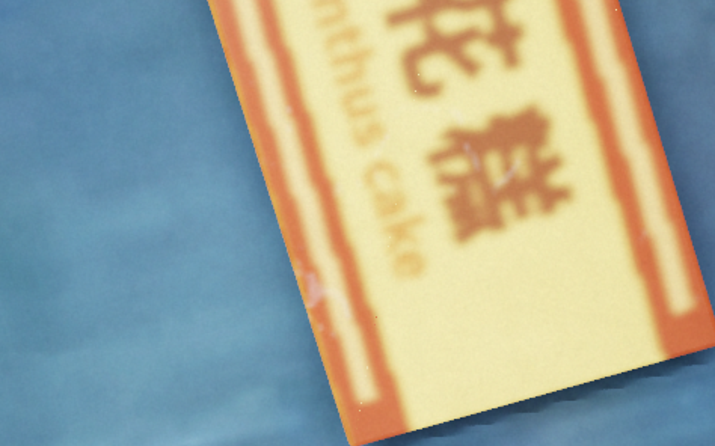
1. how far away is the point at (438, 41) from the camera in this shot
In cm, please. Return JSON.
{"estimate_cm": 17.2}
2. how far is it the point at (438, 41) to the point at (395, 187)
In cm, please. Return JSON.
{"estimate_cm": 2.5}
3. Is the point at (664, 264) at less than 8 cm from the camera? Return JSON.
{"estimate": false}
4. What's the camera's distance to the point at (421, 56), in cm? Return JSON.
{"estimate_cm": 17.2}
5. I want to know how far the point at (664, 264) is from the point at (506, 149). In cm, please. Return JSON.
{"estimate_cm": 3.2}
